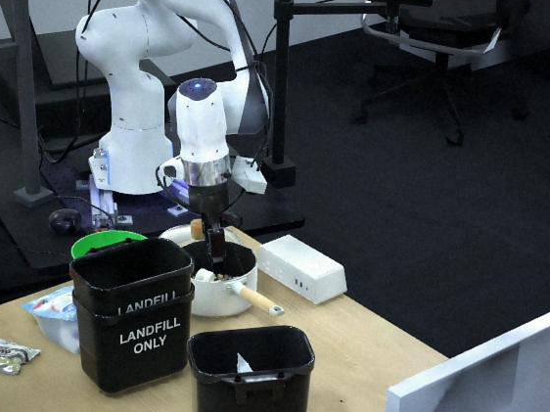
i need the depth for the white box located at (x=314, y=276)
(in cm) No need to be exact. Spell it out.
Two hundred fifty-five centimetres
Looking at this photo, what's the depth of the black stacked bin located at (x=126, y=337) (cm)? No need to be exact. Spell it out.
Two hundred twenty-three centimetres
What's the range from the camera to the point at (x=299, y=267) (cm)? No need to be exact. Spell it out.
Two hundred fifty-eight centimetres
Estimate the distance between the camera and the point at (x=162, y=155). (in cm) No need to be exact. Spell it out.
Two hundred eighty-nine centimetres
